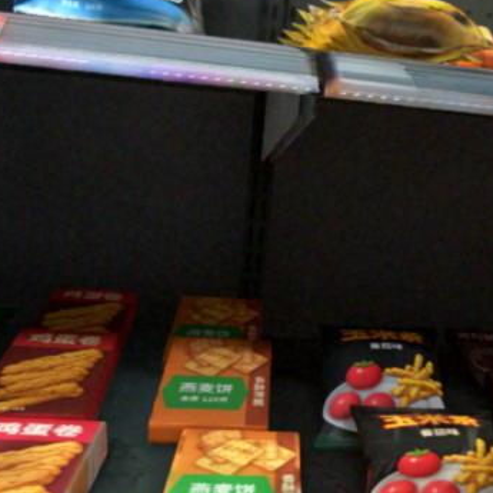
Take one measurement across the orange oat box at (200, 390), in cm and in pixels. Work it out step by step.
Actual span: about 9.9 cm
Edges: (158, 389), (269, 394)
Apparent span = sqrt((269 - 158)^2 + (394 - 389)^2) = 111 px
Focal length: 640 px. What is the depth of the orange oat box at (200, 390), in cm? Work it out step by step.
Distance = focal length * actual span / apparent span = 640 * 9.9 / 111 = 57.1 cm
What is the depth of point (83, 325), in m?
0.679
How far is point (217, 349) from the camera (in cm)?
63.4
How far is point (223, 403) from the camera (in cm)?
56.0
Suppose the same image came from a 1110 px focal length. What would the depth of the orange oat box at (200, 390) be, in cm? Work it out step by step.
Distance = focal length * actual span / apparent span = 1110 * 9.9 / 111 = 99.0 cm
